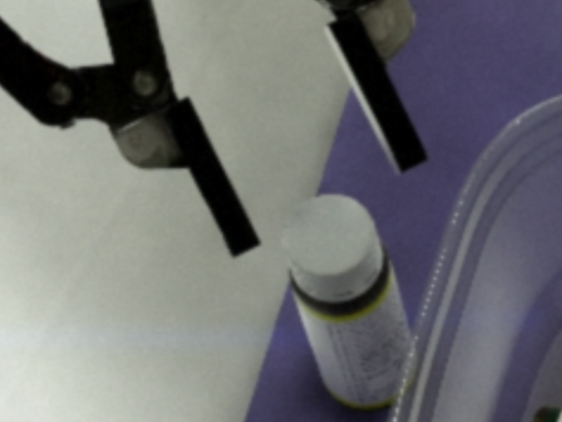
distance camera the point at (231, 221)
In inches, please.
Approximately 29.9 inches
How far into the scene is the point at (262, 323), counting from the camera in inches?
Approximately 33.0 inches
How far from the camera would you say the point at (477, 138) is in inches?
Approximately 33.4 inches
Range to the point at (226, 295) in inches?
Approximately 33.2 inches
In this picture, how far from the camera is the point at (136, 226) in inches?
Approximately 33.7 inches
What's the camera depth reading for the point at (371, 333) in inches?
Approximately 30.7 inches
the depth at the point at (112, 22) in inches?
Approximately 29.8 inches
